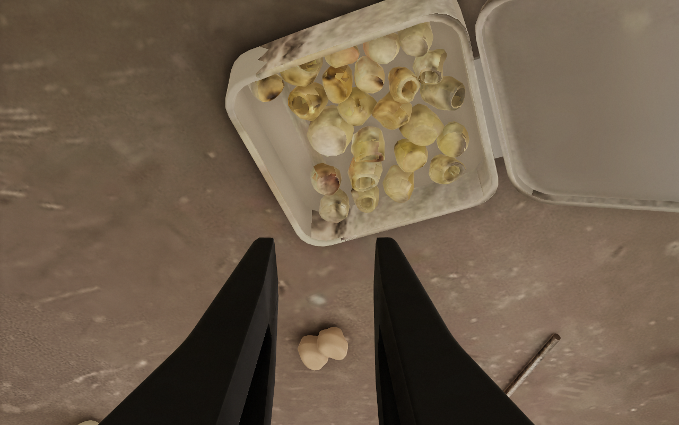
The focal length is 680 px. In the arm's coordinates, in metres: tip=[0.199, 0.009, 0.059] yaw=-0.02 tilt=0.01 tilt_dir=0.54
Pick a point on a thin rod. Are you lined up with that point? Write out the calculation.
Thin rod: at (518, 380)
Spot straight below the gripper: (326, 87)
Offset right in the image ~ 0.073 m
Offset up in the image ~ -0.137 m
Image right, in the arm's axes = (cos(yaw), sin(yaw)) = (cos(-0.02), sin(-0.02)) = (1.000, -0.020)
Image up, in the arm's axes = (-sin(yaw), cos(yaw)) = (0.020, 1.000)
Move = offset right * image right + offset up * image up = 0.073 * (1.000, -0.020) + (-0.137) * (0.020, 1.000) = (0.070, -0.138) m
Goal = tip + move = (0.199, 0.009) + (0.070, -0.138) = (0.269, -0.129) m
Distance to move = sqrt(0.070**2 + (-0.138)**2) = 0.155 m
Lined up (within 0.02 m)? 0.155 >= 0.02, so no
